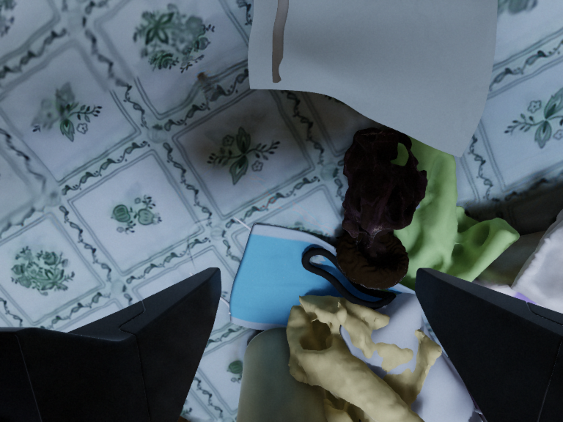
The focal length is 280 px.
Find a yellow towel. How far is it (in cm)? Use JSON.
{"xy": [366, 401], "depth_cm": 17.8}
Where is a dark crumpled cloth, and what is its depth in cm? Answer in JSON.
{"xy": [372, 184], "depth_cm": 18.2}
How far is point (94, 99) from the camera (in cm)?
20.7
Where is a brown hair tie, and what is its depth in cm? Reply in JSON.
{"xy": [398, 270], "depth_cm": 20.0}
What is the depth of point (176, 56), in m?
0.20
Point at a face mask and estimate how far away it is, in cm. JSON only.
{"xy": [412, 319], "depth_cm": 20.0}
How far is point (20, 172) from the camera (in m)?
0.22
